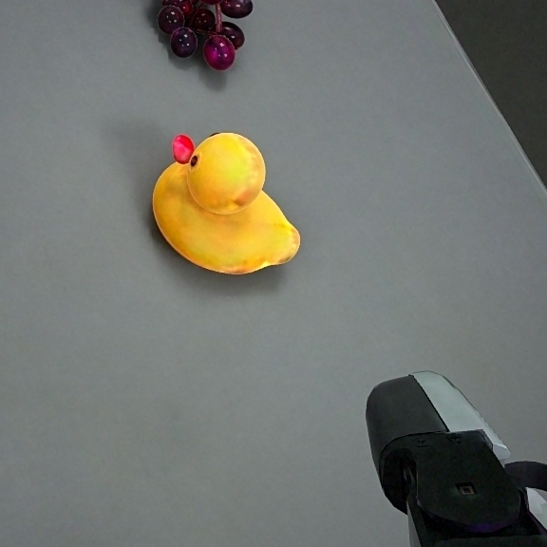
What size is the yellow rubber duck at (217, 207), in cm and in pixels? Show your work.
Real size ≈ 8.1 cm
Edges: (183, 134), (248, 272)
Size in the image = sqrt((248 - 183)^2 + (272 - 134)^2) = 153 px
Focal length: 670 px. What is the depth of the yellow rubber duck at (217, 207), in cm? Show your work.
Depth = focal length * real size / size in the image = 670 * 8.1 / 153 = 35.5 cm
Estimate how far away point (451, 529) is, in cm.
10.2
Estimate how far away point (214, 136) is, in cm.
32.8
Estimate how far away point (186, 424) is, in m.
0.337
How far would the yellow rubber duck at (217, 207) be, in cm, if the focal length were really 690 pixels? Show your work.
Depth = focal length * real size / size in the image = 690 * 8.1 / 153 = 36.5 cm
